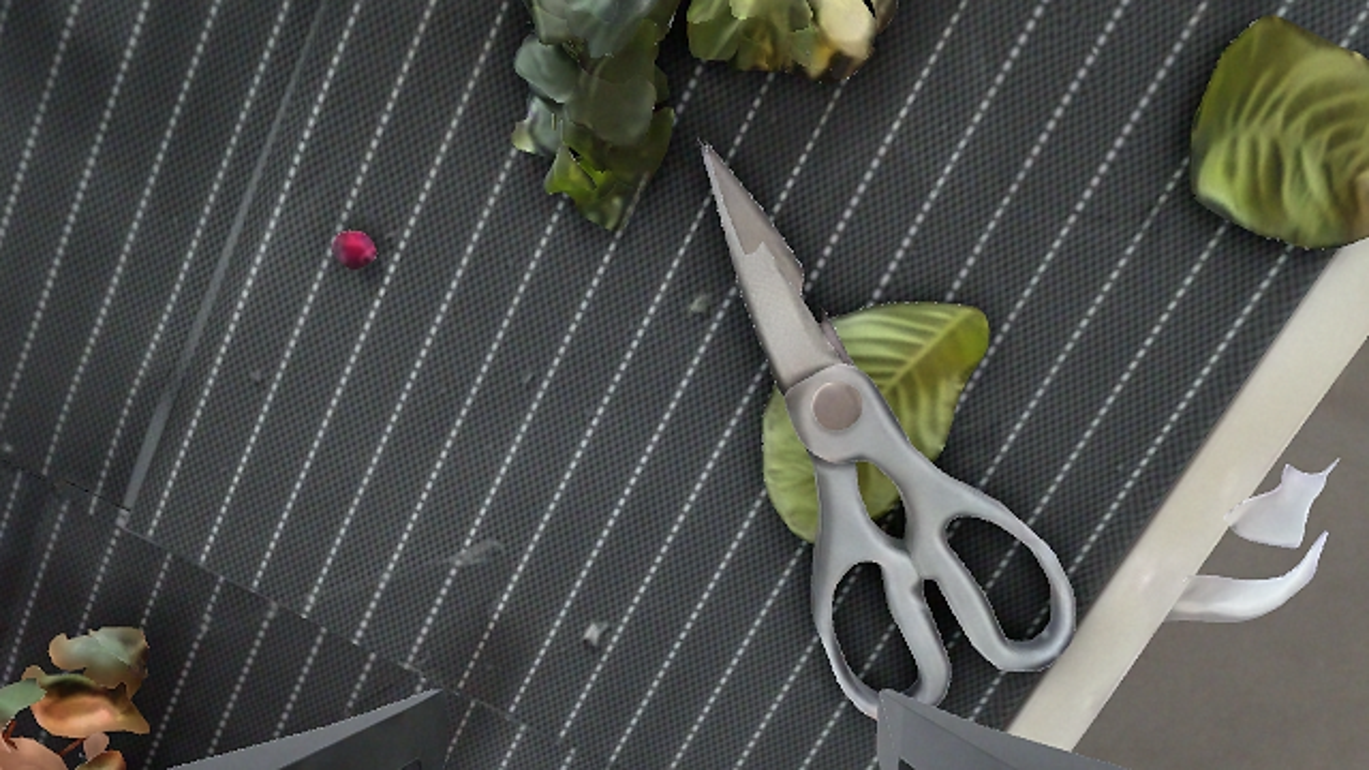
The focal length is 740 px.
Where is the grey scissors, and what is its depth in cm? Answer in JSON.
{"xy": [858, 424], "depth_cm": 22.0}
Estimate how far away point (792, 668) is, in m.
0.25
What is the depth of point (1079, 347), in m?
0.23
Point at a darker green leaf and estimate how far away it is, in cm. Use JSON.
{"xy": [1297, 82], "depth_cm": 21.0}
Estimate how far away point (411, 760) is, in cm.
13.3
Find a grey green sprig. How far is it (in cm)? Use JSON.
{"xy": [582, 86], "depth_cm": 20.8}
